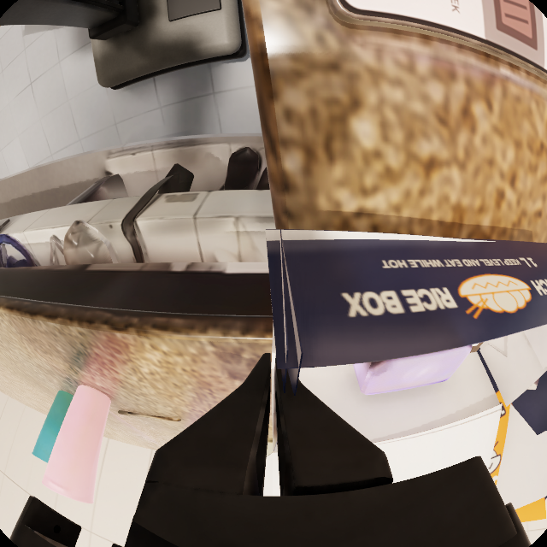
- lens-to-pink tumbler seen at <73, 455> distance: 20.9 cm.
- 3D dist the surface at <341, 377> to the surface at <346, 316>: 11.1 cm.
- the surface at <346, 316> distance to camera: 7.0 cm.
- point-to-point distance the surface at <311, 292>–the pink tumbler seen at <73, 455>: 39.0 cm.
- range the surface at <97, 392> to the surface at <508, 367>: 48.6 cm.
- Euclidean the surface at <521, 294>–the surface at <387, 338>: 7.2 cm.
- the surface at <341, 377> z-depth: 16.1 cm.
